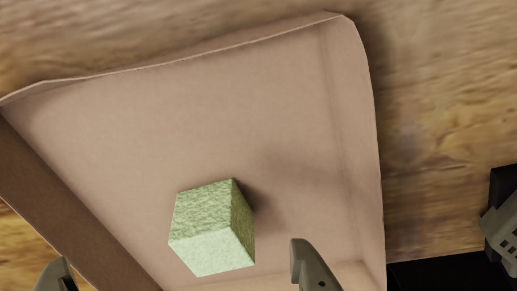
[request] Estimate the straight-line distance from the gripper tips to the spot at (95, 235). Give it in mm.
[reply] 146 millimeters
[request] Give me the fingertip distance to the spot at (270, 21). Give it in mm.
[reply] 87 millimeters
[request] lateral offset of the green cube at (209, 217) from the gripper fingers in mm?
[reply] Left by 14 millimeters
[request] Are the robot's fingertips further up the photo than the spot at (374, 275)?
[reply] Yes
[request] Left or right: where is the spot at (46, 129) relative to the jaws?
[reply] Left
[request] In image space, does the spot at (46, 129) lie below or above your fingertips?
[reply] Above
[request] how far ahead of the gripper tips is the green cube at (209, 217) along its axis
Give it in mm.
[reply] 54 millimeters
